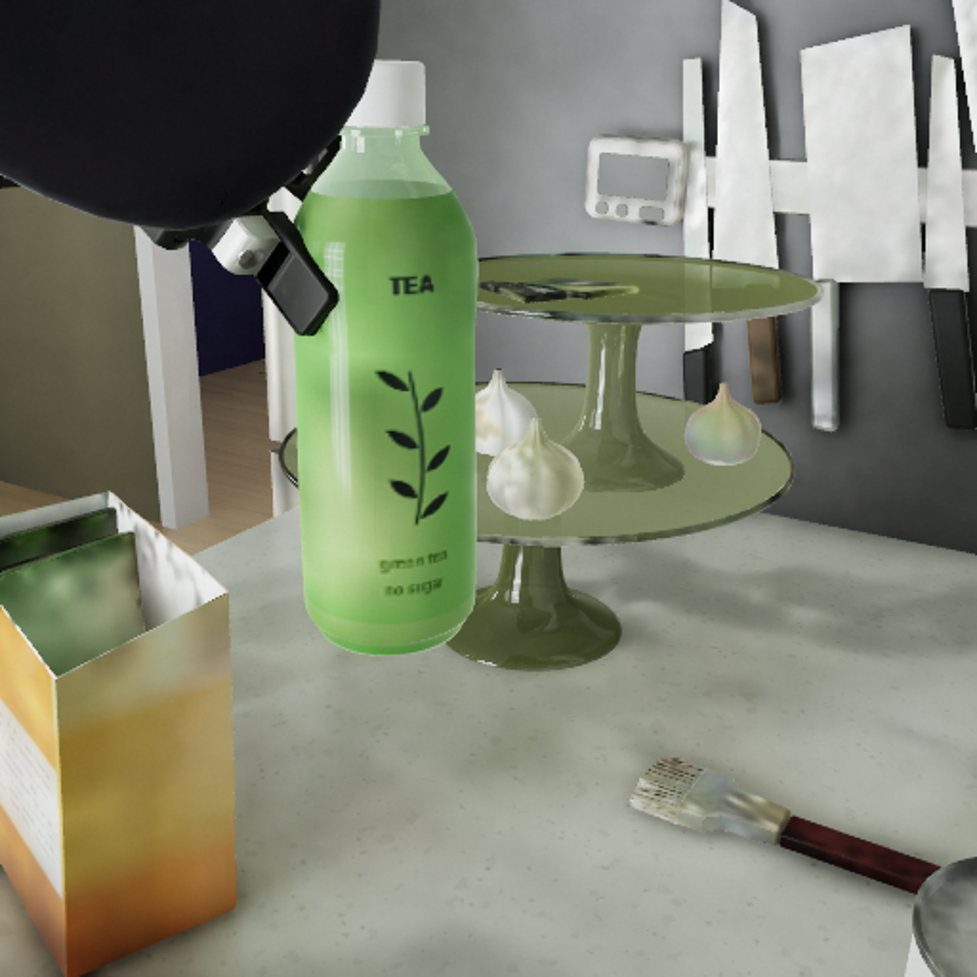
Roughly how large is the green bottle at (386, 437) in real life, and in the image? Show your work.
Physical size ≈ 18.4 cm
Edges: (386, 128), (386, 655)
Size in the image = 655 - 128 = 527 px
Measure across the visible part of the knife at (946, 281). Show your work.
Physical size ≈ 24.7 cm
Edges: (932, 66), (956, 429)
Size in the image = √((956 - 932)² + (429 - 66)²) = 364 px
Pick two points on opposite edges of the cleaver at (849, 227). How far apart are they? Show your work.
Physical size ≈ 7.4 cm
Edges: (811, 229), (919, 226)
Size in the image = √((919 - 811)² + (229 - 226)²) = 108 px
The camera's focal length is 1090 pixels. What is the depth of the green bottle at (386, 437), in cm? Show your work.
Depth = focal length × physical size / size in the image = 1090 × 18.4 / 527 = 38.1 cm
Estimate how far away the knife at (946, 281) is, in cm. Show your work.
Depth = focal length × physical size / size in the image = 1090 × 24.7 / 364 = 74.0 cm
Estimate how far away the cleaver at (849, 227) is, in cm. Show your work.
Depth = focal length × physical size / size in the image = 1090 × 7.4 / 108 = 74.7 cm
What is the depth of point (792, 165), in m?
0.787
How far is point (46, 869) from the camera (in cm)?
40.6
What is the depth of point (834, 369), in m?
0.806
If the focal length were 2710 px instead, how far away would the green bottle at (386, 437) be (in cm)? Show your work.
Depth = focal length × physical size / size in the image = 2710 × 18.4 / 527 = 94.6 cm
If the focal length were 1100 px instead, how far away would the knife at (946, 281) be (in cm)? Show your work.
Depth = focal length × physical size / size in the image = 1100 × 24.7 / 364 = 74.6 cm
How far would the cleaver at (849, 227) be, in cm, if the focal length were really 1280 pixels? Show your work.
Depth = focal length × physical size / size in the image = 1280 × 7.4 / 108 = 87.7 cm
